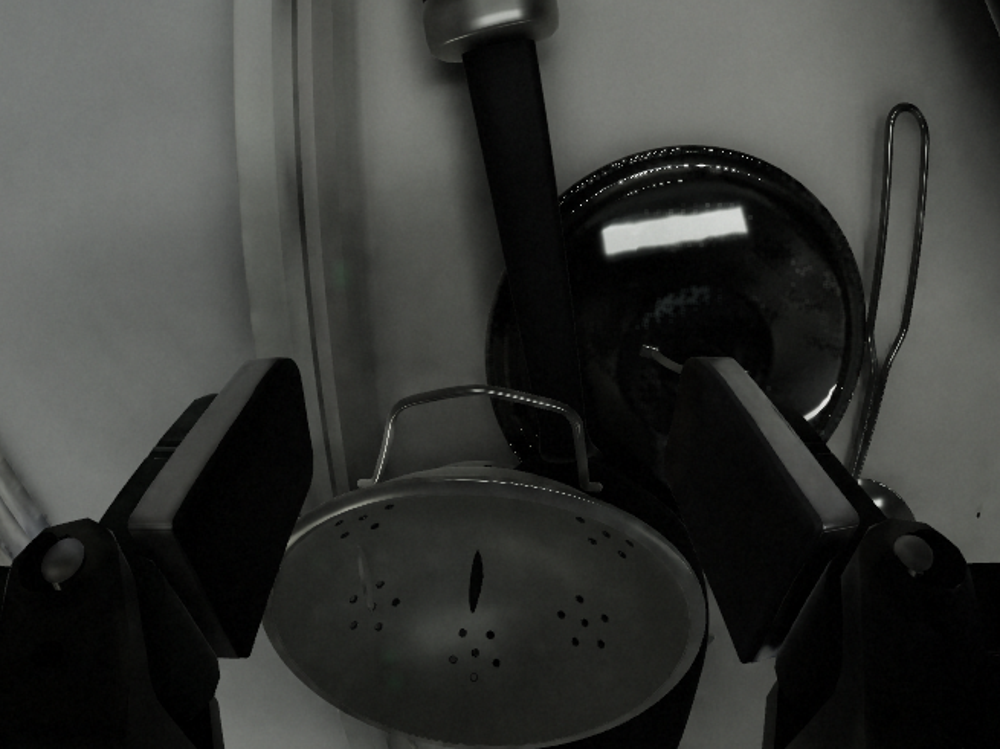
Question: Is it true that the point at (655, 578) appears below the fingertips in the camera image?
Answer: Yes.

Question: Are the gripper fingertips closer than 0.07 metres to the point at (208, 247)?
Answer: no

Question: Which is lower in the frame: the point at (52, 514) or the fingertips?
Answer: The point at (52, 514).

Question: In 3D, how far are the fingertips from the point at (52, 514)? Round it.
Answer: 0.20 metres.

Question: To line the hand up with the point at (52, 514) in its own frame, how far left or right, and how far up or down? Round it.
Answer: Left 0.17 metres and down 0.10 metres.

